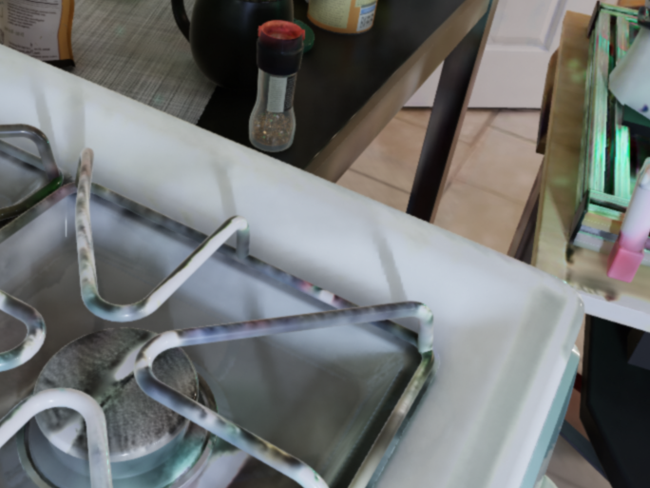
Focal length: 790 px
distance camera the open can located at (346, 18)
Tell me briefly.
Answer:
Around 948 mm.
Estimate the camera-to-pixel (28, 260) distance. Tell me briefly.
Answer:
The camera is 398 mm from pixel (28, 260).
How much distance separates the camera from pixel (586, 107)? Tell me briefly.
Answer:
Pixel (586, 107) sits about 902 mm away.
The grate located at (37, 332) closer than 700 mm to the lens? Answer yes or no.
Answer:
yes
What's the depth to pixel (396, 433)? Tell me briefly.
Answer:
About 330 mm.
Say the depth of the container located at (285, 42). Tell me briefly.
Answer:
681 mm, roughly.
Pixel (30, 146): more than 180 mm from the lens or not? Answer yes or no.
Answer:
yes
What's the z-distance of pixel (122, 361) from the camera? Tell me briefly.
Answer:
Its depth is about 323 mm.
